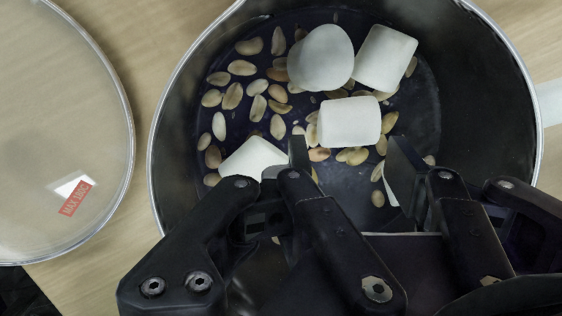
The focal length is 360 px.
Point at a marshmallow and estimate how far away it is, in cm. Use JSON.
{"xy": [355, 126], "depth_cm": 18.5}
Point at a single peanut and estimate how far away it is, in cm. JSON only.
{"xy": [212, 95], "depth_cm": 20.3}
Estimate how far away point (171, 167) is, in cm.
17.1
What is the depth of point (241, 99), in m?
0.210
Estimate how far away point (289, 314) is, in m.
0.076
